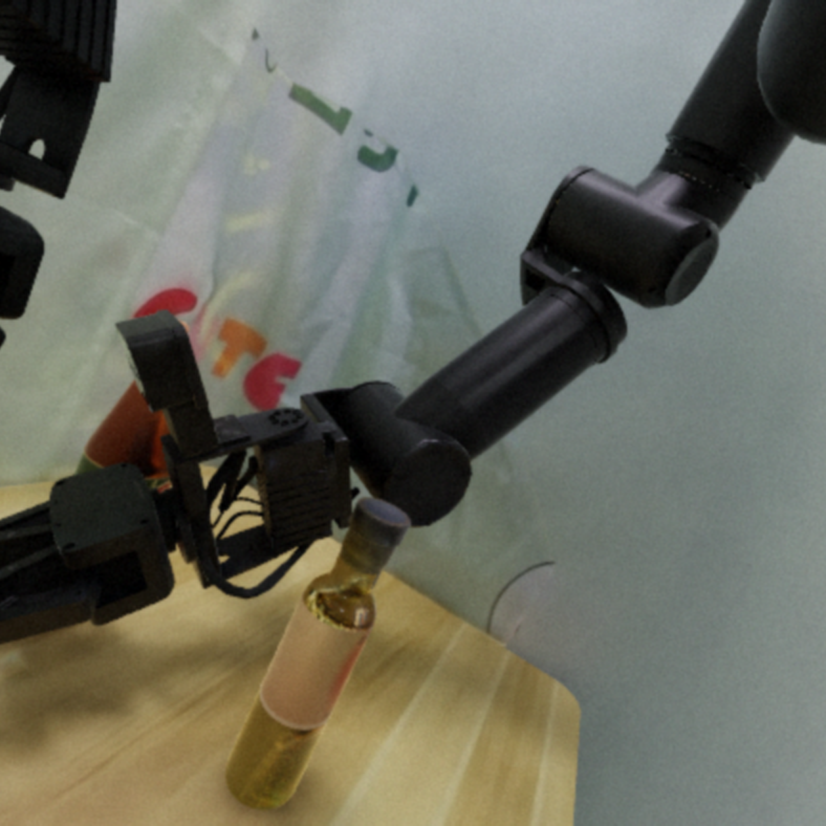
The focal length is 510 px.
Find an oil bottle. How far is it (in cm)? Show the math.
Pixel: (326, 639)
Edge pixels: (249, 806), (355, 570)
Size in pixels = sqrt((355 - 249)^2 + (806 - 570)^2) = 259 px
Real size ≈ 14.9 cm
Distance = focal length * real size / size in pixels = 510 * 14.9 / 259 = 29.3 cm
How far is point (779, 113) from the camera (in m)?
0.200
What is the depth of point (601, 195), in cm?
40.3
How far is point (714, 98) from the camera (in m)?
0.373
